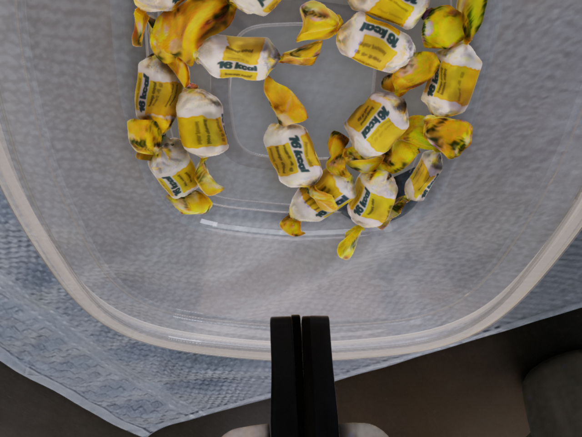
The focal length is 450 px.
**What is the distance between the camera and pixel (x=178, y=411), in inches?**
12.8 inches.

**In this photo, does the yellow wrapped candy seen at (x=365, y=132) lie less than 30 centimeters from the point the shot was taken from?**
Yes.

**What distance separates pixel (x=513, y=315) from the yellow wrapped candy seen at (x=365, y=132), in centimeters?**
16.6 centimeters.

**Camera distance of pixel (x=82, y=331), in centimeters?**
26.1 centimeters.

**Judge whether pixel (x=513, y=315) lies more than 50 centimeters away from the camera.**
No.

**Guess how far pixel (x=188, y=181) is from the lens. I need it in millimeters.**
177 millimeters.

